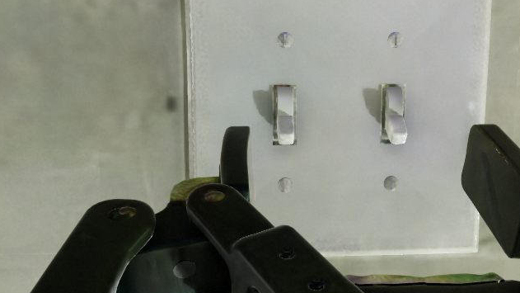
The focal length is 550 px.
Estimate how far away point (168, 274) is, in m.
0.115
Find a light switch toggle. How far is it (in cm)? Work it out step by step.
Position in the image: (395, 115)
Opposite edges: (395, 86), (395, 143)
Size in pixels = 143 - 86 = 57 px
True size ~ 2.5 cm
Depth = focal length * true size / size in pixels = 550 * 2.5 / 57 = 24.1 cm
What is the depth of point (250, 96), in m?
0.229
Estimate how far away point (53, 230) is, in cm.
23.6
